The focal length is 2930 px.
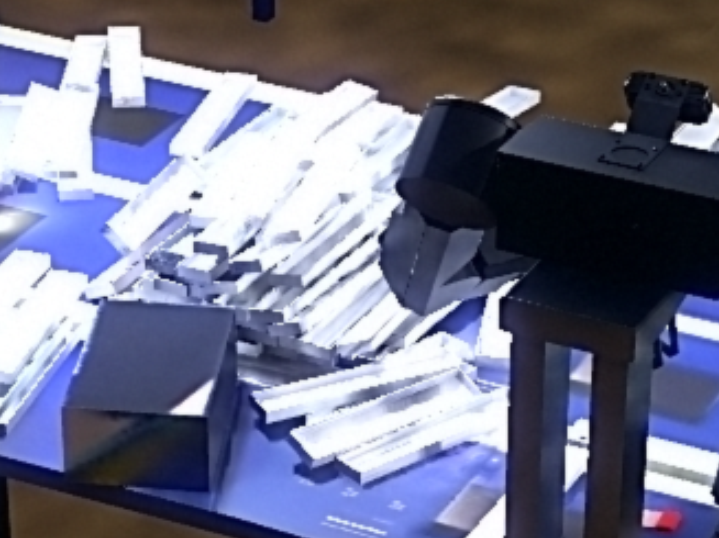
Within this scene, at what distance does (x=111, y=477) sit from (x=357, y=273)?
1.903 feet

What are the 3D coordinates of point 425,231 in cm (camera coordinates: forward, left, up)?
(330.3, -7.4, 4.2)

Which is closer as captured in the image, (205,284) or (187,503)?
(187,503)

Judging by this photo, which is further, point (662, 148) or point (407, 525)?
point (407, 525)

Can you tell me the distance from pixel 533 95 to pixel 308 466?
3.450 feet

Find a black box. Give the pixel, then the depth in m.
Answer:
(139,422), 3.747 m

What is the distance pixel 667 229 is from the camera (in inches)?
120.38

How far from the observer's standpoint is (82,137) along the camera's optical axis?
470.7 centimetres

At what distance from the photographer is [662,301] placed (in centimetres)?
306.8

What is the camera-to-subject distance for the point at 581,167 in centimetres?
308.0

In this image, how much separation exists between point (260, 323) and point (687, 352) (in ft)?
1.98

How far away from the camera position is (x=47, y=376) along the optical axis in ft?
13.23

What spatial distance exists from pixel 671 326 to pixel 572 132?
68.0 cm

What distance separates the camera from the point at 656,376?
4060 millimetres

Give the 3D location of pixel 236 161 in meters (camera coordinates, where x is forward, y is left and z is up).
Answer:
(4.379, 0.183, 0.160)

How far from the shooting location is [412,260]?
3416 millimetres

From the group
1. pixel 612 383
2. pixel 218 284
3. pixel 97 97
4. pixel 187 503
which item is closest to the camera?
pixel 612 383

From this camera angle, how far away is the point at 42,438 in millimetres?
3903
